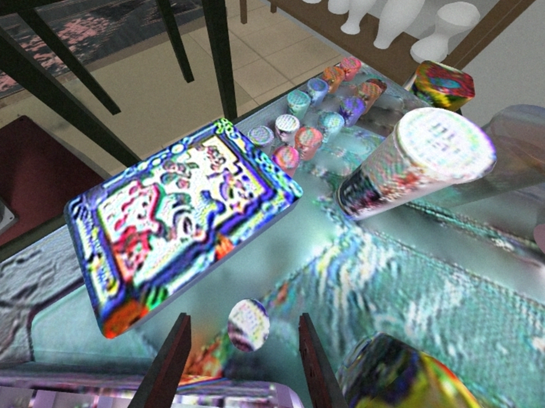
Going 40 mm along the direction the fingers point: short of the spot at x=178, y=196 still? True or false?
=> true
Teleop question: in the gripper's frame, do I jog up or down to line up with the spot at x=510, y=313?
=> down
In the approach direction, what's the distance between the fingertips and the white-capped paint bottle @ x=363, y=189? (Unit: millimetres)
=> 53
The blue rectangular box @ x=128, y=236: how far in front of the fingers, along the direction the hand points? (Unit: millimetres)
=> 59
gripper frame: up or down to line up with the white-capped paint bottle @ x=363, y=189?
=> up
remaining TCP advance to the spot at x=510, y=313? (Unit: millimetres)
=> 57
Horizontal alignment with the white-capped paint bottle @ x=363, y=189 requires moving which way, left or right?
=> right
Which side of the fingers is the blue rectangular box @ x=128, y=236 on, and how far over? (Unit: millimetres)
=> 110 to the left
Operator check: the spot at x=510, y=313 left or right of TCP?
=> right
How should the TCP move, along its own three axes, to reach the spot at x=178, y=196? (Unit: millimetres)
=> 71 to the left, 68 up, 78 forward
